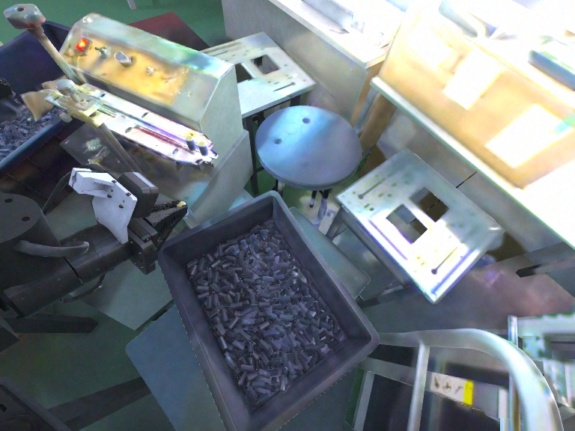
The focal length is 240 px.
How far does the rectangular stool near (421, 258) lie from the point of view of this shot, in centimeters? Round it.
61 centimeters
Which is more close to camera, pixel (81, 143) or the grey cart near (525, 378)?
the grey cart near (525, 378)
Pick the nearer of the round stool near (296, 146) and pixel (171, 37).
the round stool near (296, 146)
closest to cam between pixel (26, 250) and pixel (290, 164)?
pixel (26, 250)
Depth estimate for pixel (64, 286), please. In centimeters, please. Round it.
25 centimeters
